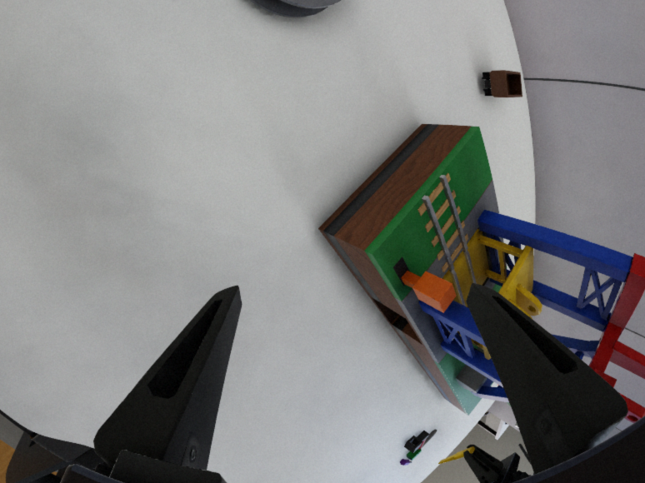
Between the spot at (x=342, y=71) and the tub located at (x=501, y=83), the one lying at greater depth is the tub located at (x=501, y=83).
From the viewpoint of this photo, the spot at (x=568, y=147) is 0.304 meters away.
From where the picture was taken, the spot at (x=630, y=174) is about 0.239 meters away.
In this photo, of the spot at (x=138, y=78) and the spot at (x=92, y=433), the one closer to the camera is the spot at (x=138, y=78).
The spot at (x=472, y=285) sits 0.106 meters from the camera.
